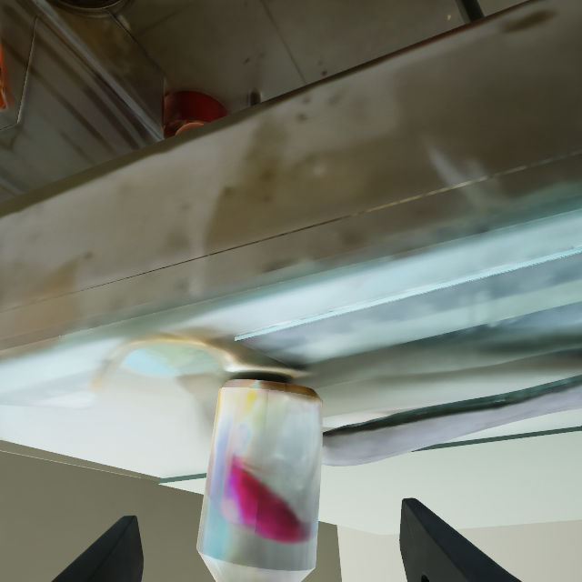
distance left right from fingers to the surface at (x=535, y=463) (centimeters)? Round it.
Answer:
13 centimeters to the right
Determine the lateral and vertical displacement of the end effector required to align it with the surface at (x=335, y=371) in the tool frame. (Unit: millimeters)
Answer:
16 millimeters to the right, 28 millimeters up
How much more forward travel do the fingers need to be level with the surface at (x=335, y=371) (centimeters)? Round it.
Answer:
2 centimeters
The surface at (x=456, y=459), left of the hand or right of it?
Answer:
right
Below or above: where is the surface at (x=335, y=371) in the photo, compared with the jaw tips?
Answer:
above
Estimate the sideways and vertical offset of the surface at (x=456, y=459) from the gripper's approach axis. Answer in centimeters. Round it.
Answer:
9 centimeters to the right, 6 centimeters down
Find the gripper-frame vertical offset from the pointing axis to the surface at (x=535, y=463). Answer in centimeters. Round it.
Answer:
7 centimeters down
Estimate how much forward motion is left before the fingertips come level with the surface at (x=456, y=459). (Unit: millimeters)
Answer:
92 millimeters
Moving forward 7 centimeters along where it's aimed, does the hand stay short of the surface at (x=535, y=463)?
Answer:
yes
